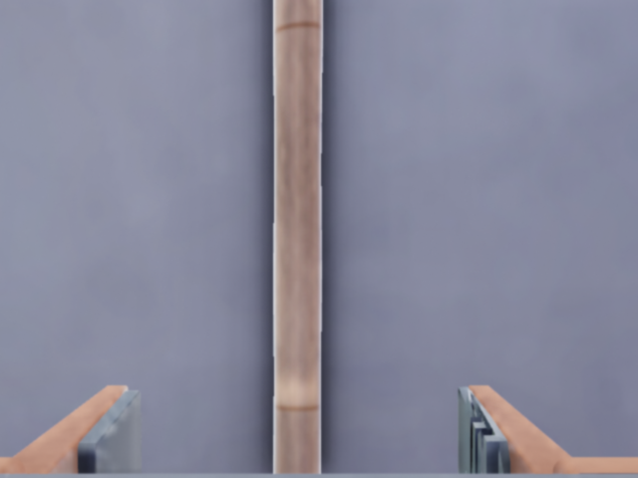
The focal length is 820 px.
depth at point (307, 331): 13 inches
the cane stick at (304, 358) observed depth: 13 inches
point (278, 166) depth estimate: 13 inches
depth of point (309, 467): 14 inches
